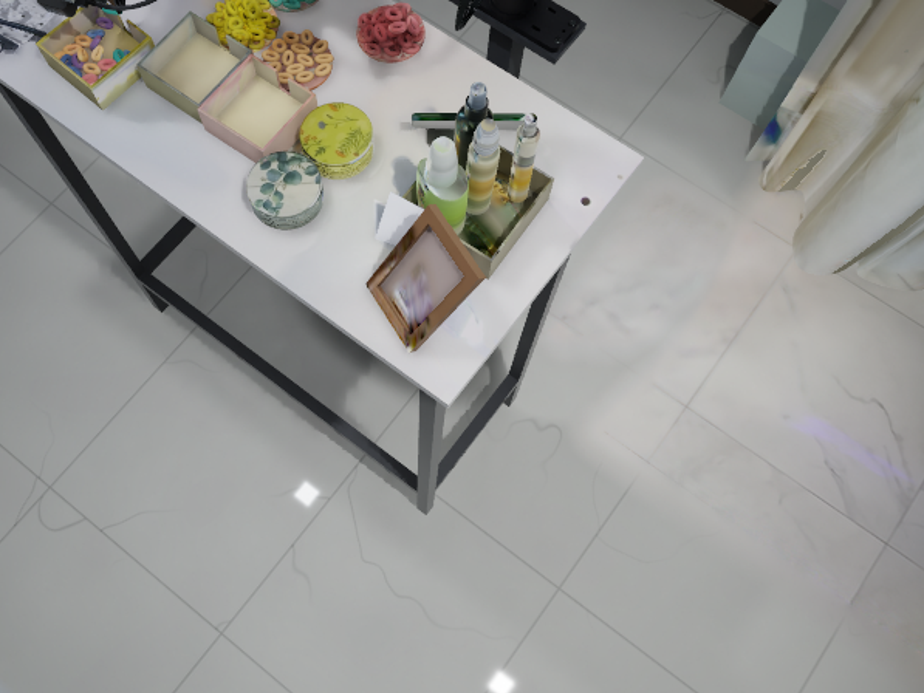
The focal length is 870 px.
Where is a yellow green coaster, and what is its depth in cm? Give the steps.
Position in the image: (321, 141)
Edges: (298, 134), (372, 134)
Size in pixels = 372 - 298 = 74 px
Physical size ≈ 10.1 cm
Depth = focal length × physical size / size in pixels = 870 × 10.1 / 74 = 118.7 cm
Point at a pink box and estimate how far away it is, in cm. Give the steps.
Position in the image: (242, 122)
Edges: (232, 148), (278, 77)
Size in pixels = √((278 - 232)² + (148 - 77)²) = 85 px
Physical size ≈ 12.1 cm
Depth = focal length × physical size / size in pixels = 870 × 12.1 / 85 = 123.8 cm
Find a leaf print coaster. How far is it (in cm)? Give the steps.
Position in the image: (293, 178)
Edges: (246, 184), (321, 184)
Size in pixels = 321 - 246 = 75 px
Physical size ≈ 10.2 cm
Depth = focal length × physical size / size in pixels = 870 × 10.2 / 75 = 118.3 cm
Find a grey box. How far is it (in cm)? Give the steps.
Position in the image: (181, 82)
Edges: (165, 98), (216, 29)
Size in pixels = √((216 - 165)² + (98 - 29)²) = 86 px
Physical size ≈ 12.3 cm
Depth = focal length × physical size / size in pixels = 870 × 12.3 / 86 = 124.4 cm
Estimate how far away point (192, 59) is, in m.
1.260
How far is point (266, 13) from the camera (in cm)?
127.1
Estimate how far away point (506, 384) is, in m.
2.074
